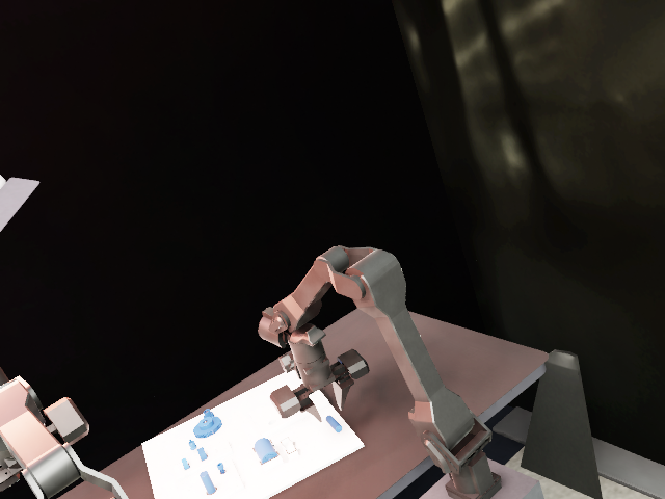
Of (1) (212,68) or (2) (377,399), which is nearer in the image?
(2) (377,399)

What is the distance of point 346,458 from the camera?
129.2 cm

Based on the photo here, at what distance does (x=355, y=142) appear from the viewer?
223.7 cm

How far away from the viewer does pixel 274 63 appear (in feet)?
6.715

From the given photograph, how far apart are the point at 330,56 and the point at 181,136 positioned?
0.541m

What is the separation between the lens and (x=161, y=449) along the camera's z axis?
4.964 ft

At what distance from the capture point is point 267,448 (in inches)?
52.44

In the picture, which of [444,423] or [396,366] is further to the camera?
[396,366]

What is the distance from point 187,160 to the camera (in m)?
1.933

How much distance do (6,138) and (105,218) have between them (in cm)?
29.9

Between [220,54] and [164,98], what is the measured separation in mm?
205

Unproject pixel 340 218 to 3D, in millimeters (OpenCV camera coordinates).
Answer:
(24, -96, 2237)

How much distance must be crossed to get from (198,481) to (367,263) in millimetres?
610

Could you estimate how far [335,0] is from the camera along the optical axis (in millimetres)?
2135

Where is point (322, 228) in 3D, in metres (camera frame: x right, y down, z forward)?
(-0.030, -0.066, 2.203)

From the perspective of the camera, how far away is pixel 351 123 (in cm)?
222.0

